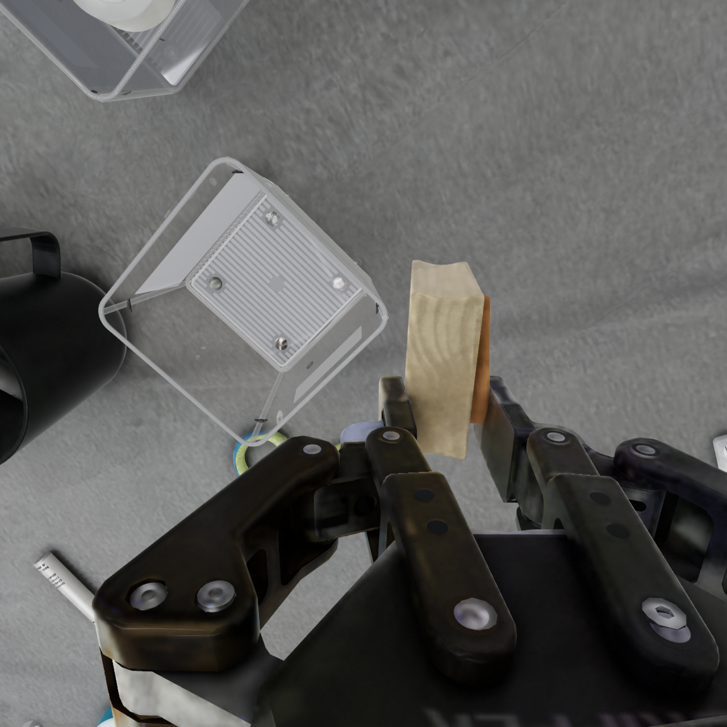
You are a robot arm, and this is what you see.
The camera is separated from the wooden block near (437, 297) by 144 mm.
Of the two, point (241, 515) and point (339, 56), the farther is point (339, 56).
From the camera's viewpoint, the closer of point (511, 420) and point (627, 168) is point (511, 420).
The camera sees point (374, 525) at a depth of 125 mm.
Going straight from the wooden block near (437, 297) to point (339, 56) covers 190 mm.
